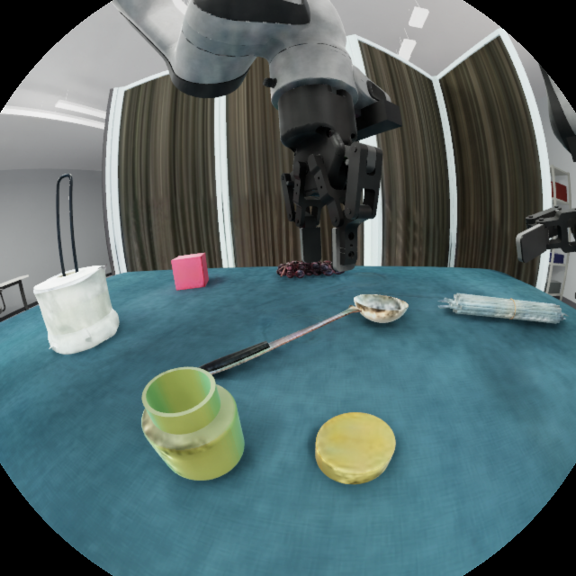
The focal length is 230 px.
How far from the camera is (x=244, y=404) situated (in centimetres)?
16.3

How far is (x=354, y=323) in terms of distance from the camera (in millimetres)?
289

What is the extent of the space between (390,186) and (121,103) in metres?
1.39

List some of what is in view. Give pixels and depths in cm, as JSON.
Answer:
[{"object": "paper towel roll", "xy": [94, 319], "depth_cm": 24.7}, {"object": "pink block", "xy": [190, 274], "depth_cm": 49.0}, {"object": "ladle", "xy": [374, 310], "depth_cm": 25.5}, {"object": "green jar", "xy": [178, 407], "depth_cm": 12.4}]

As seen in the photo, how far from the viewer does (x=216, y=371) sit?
0.632ft

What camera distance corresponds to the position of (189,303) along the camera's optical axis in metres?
0.40

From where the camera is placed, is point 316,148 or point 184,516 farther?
point 316,148

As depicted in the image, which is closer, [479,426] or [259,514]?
[259,514]

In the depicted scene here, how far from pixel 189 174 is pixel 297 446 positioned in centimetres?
105.3

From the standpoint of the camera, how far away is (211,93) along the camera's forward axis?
0.20 metres

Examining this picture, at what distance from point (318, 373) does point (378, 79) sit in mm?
1118

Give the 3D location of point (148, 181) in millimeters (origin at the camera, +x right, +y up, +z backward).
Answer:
(-644, 494, -864)

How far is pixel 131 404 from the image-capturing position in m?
0.15

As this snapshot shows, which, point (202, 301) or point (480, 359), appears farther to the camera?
point (202, 301)

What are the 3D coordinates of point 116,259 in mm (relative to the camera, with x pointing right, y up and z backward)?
(-853, 141, -932)

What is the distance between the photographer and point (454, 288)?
0.39 metres

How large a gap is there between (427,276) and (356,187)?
0.44 metres

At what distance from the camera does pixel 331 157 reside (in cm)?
16.8
